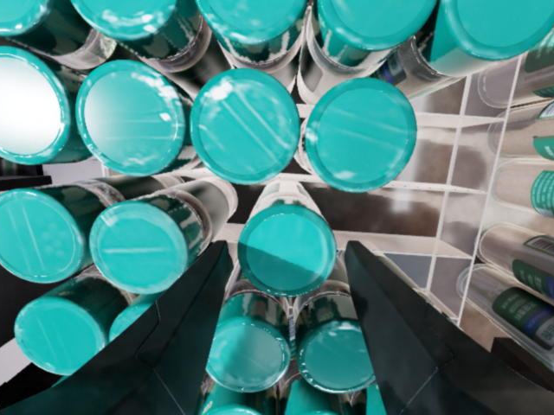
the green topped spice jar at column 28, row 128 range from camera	3.5 in
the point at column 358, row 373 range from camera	4.3 in
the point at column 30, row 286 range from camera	11.4 in
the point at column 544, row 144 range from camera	6.0 in
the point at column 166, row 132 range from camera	3.5 in
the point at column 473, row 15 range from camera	3.1 in
